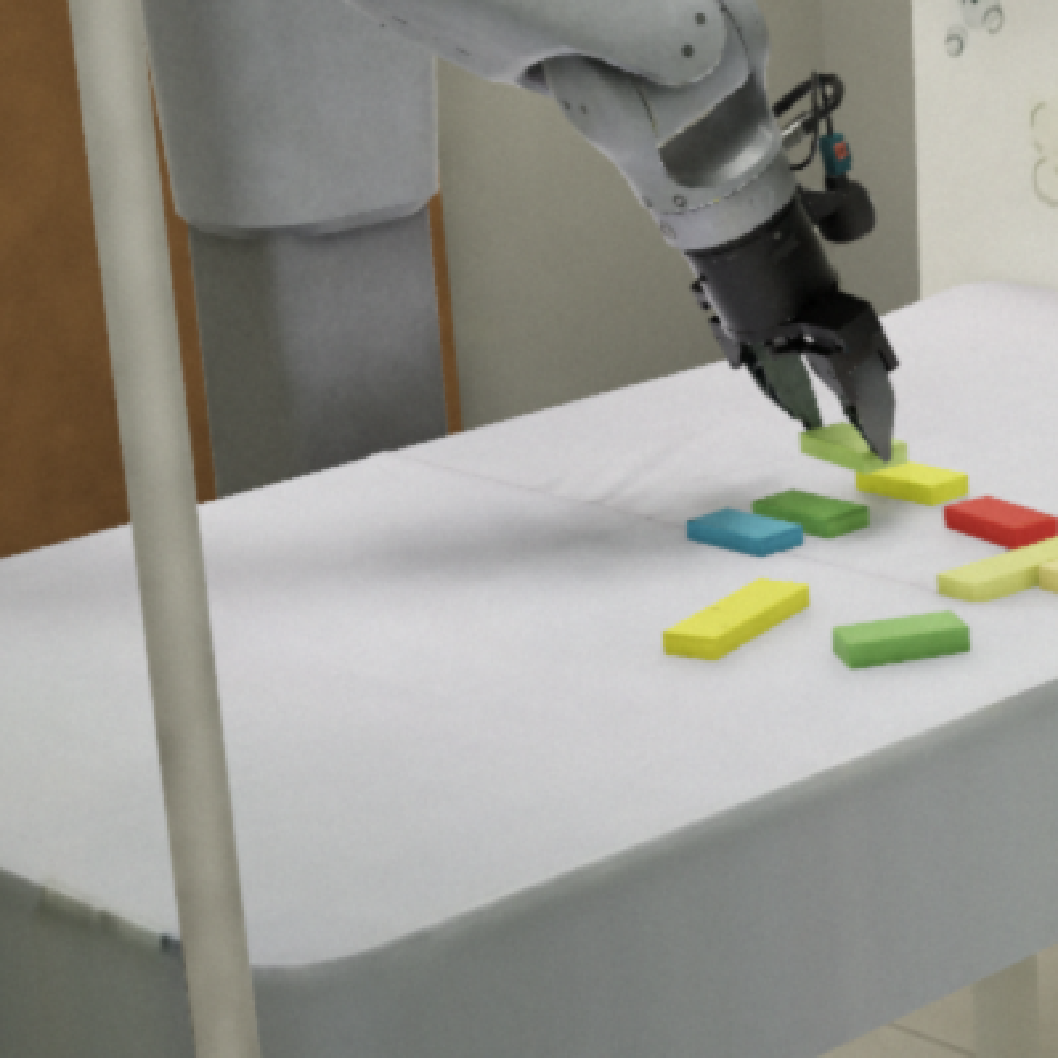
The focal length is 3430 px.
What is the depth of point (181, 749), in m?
1.140
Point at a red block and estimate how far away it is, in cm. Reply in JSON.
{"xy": [974, 523], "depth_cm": 180.8}
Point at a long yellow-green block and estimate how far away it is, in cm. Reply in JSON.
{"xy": [1014, 574], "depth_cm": 171.1}
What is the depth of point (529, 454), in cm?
202.3
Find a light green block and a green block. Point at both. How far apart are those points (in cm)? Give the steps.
Light green block: at (833, 449), depth: about 185.8 cm
Green block: at (918, 640), depth: about 161.9 cm
Gap in the image plane: about 10.4 cm
Depth gap = 185.8 - 161.9 = 23.9 cm
Distance = sqrt(gap in the image plane^2 + depth gap^2) = sqrt(10.4^2 + 23.9^2) = 26.1 cm
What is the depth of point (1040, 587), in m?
1.717
